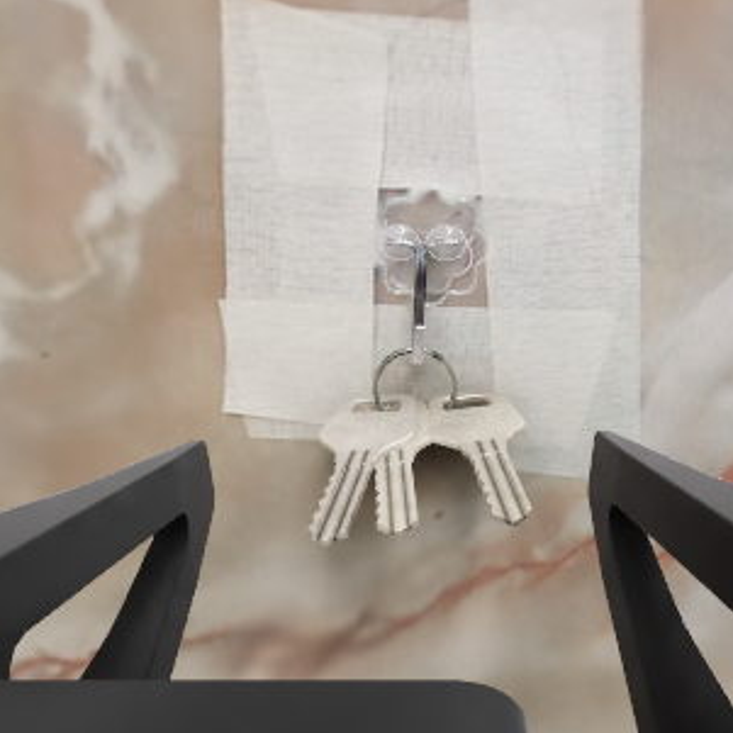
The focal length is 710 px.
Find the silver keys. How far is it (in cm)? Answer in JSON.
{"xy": [405, 420], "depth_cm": 15.9}
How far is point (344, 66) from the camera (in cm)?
14.8
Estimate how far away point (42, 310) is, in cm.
16.5
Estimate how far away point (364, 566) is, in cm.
19.0
